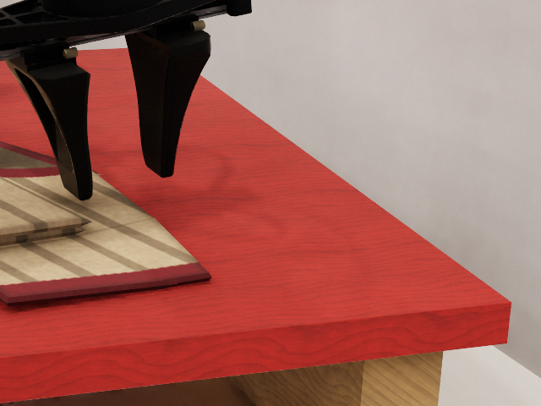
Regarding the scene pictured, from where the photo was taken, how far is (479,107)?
1.114 m

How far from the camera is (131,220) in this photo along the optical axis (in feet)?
3.078

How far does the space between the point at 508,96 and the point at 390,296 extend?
0.244 meters

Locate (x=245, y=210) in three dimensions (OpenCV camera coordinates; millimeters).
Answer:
(-12, 4, 976)

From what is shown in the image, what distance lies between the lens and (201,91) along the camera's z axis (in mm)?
1170

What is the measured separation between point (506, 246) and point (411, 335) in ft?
0.821

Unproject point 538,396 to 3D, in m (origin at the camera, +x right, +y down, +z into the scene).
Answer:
(0.139, 0.101, 1.039)

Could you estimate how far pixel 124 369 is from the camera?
0.814 m

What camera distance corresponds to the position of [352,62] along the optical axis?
1236mm

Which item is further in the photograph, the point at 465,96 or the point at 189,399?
the point at 465,96

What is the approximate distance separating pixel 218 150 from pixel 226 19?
0.336 meters

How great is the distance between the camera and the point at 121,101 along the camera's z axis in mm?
1139

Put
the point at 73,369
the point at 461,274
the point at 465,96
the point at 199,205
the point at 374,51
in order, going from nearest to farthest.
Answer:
1. the point at 73,369
2. the point at 461,274
3. the point at 199,205
4. the point at 465,96
5. the point at 374,51

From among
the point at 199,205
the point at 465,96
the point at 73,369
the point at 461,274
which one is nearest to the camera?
the point at 73,369

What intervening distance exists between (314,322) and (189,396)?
7.22 inches

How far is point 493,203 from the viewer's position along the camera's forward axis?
1.112 meters

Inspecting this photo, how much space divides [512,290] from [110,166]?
0.239m

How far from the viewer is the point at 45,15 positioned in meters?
0.914

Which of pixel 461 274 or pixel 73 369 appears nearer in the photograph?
pixel 73 369

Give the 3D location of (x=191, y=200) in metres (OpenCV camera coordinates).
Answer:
(-0.039, -0.001, 0.985)

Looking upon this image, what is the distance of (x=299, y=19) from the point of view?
4.234 feet

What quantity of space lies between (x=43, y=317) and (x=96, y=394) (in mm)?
182

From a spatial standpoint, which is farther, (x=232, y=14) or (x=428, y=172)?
(x=428, y=172)
